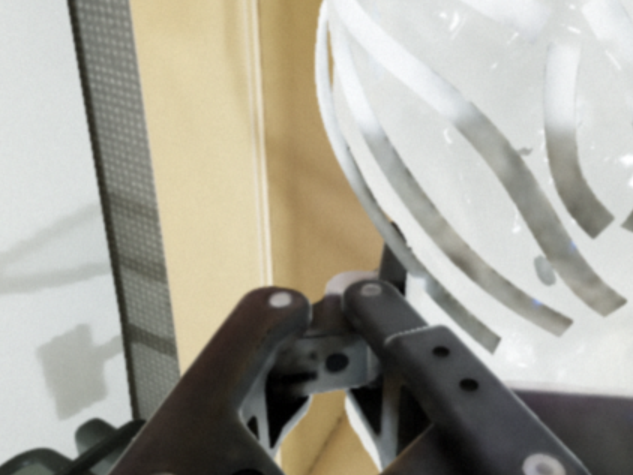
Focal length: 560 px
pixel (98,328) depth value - 1866 mm
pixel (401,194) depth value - 111 mm
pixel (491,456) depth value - 73 mm
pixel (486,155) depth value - 94 mm
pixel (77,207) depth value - 1686 mm
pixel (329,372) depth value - 121 mm
